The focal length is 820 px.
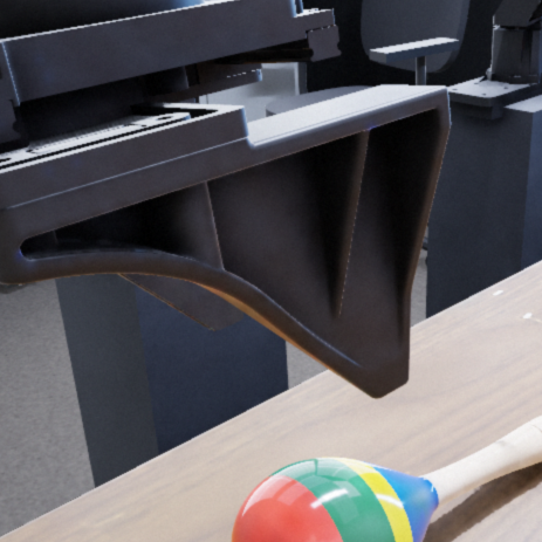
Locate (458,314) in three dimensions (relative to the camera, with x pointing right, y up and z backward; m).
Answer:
(0.108, -0.025, -0.473)

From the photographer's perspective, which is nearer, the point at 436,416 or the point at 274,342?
the point at 436,416

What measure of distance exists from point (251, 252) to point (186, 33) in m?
0.04

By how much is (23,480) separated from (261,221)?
5.612 feet

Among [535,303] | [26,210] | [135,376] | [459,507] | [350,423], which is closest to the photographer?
[26,210]

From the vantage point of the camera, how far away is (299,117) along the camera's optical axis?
0.539 ft

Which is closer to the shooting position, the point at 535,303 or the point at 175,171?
the point at 175,171

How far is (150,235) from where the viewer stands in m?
0.15

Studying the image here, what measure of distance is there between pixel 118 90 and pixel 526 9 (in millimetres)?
814

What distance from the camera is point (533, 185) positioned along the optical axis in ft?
3.01

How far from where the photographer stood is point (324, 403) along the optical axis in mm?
399

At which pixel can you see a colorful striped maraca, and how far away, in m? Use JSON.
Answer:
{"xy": [354, 523], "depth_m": 0.251}

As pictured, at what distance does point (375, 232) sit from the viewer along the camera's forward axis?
19.3cm

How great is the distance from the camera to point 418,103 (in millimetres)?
169

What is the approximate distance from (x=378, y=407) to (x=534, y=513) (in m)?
0.09

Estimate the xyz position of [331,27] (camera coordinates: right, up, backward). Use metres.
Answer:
(0.014, 0.054, -0.184)

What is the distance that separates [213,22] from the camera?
166 millimetres

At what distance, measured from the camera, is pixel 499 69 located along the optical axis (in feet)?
3.08
